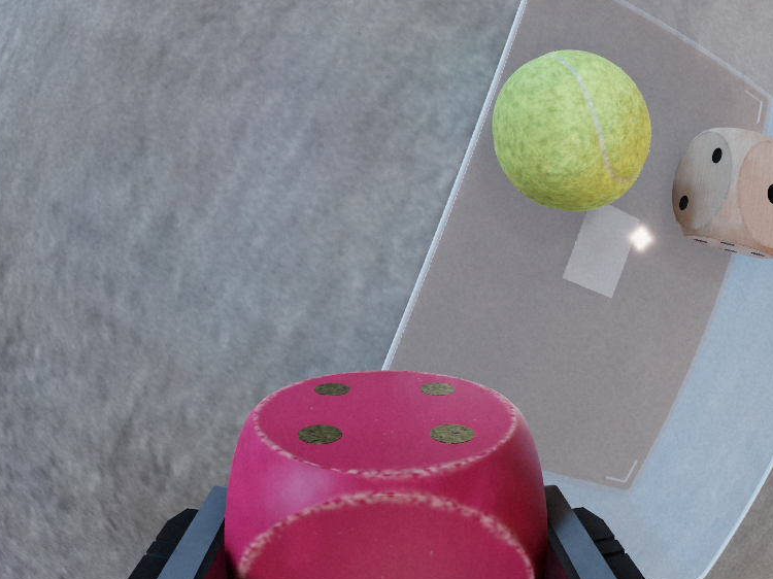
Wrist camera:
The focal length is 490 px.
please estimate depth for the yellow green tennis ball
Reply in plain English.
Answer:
Estimated at 14.5cm.
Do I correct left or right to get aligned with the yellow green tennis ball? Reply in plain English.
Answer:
For the yellow green tennis ball, it's right.
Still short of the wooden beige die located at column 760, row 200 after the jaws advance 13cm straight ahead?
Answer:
no
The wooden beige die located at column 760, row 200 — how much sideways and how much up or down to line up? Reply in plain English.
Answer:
Approximately 15.5cm to the right and 6.9cm up.
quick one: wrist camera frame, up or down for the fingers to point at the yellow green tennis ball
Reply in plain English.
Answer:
Shift up, then it points at the yellow green tennis ball.
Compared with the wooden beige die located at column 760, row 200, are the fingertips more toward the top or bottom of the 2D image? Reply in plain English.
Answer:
The fingertips are closer to the bottom edge than the wooden beige die located at column 760, row 200.
